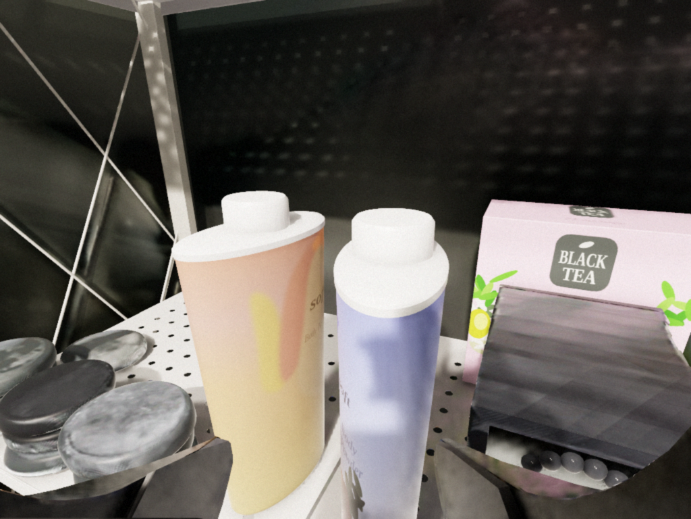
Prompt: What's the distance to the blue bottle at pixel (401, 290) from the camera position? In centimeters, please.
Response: 14.8 centimeters

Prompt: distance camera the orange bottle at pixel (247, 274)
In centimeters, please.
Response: 20.9 centimeters

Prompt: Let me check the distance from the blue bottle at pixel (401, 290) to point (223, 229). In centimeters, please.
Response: 12.3 centimeters

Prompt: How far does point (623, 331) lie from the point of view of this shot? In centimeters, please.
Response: 27.1 centimeters

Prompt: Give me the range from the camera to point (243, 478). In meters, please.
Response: 0.252 meters

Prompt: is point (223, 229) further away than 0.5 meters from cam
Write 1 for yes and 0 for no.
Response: 0

